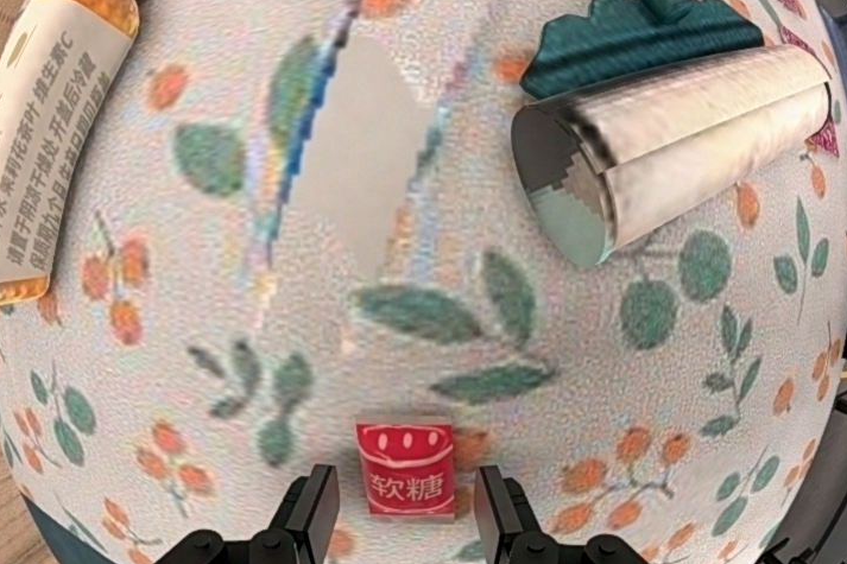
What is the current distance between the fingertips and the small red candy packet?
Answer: ~0.9 cm
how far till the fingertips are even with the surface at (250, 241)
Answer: ~1.8 cm
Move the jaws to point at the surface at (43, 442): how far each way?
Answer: Left by 25.3 cm and down by 3.8 cm
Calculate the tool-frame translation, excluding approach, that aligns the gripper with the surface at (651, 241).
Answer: Right by 9.6 cm and up by 8.9 cm
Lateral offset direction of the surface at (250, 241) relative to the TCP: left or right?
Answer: Left
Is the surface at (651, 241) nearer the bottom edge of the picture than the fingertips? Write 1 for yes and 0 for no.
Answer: 0
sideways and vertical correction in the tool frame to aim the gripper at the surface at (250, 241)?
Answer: Left by 5.6 cm and up by 8.7 cm
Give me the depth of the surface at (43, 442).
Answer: ~13.1 cm
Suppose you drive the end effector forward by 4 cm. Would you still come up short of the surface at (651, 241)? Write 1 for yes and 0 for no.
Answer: 0
